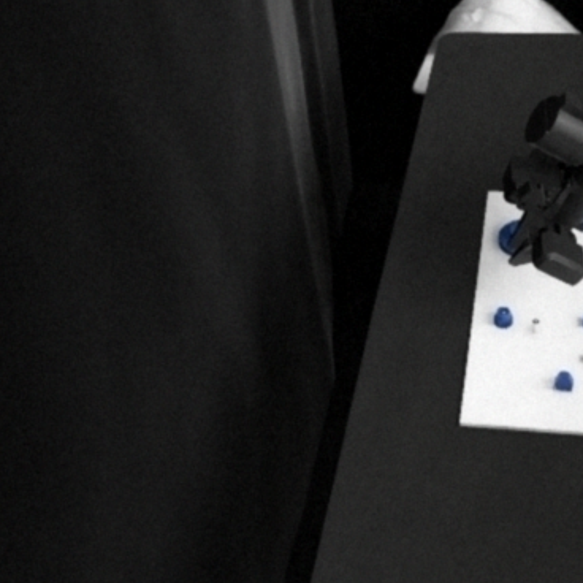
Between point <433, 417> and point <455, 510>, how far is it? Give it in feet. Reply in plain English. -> The vector from point <455, 510> to point <433, 417> has a length of 0.4 feet.
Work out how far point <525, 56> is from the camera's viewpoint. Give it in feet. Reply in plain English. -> From where the picture was taken, point <525, 56> is about 5.9 feet away.
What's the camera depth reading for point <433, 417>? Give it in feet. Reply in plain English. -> The depth of point <433, 417> is 4.5 feet.
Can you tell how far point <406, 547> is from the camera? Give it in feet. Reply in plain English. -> The distance from the camera to point <406, 547> is 4.1 feet.
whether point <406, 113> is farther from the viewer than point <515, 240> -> yes
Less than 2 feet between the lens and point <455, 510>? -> no
